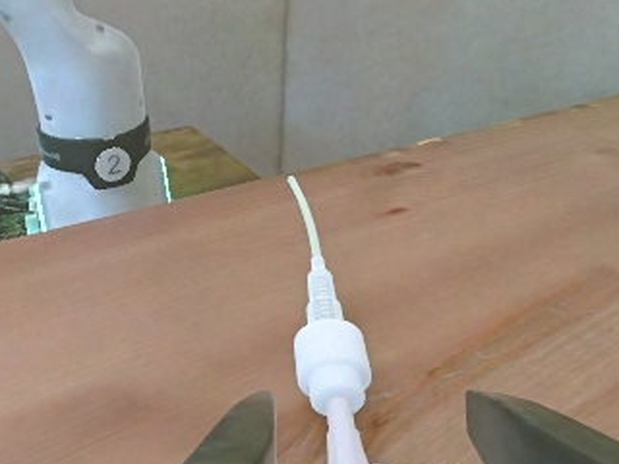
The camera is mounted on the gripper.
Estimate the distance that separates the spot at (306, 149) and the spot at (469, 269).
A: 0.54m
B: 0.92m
B

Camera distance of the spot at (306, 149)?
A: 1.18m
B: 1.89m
A

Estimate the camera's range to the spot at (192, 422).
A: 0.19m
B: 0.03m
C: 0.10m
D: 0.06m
A

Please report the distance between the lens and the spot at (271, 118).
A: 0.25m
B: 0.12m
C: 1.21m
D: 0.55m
C

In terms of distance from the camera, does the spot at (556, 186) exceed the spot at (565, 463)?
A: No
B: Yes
B

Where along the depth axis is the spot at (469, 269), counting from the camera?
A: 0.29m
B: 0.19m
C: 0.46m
A

